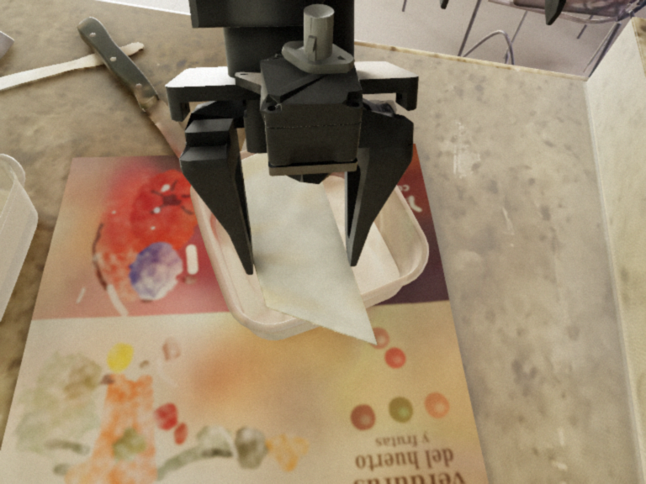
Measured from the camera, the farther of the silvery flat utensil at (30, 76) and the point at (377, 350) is the silvery flat utensil at (30, 76).
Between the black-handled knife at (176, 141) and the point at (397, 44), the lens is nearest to the black-handled knife at (176, 141).
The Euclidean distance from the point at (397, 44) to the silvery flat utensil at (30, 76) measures 169 centimeters.
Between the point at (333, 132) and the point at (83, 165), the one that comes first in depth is the point at (333, 132).
